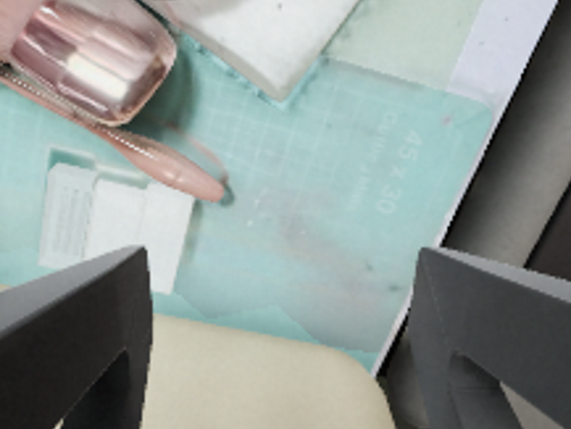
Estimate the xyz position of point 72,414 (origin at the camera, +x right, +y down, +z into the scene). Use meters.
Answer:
(-0.024, 0.022, 0.056)

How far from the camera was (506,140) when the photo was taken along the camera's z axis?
0.454 metres

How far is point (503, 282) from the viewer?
0.049 m

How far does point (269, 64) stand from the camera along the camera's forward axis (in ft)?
0.557

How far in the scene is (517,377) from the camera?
0.156 feet

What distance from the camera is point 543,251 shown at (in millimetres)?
444

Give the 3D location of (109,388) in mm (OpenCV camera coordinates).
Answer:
(-20, 20, 59)

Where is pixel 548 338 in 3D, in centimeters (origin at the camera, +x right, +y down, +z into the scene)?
(2.0, 1.0, 4.3)

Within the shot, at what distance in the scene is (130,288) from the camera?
0.193 ft

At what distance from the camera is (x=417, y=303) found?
7.3 cm

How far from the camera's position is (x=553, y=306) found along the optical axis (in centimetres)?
4.2

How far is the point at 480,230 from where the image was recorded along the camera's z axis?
46.8cm
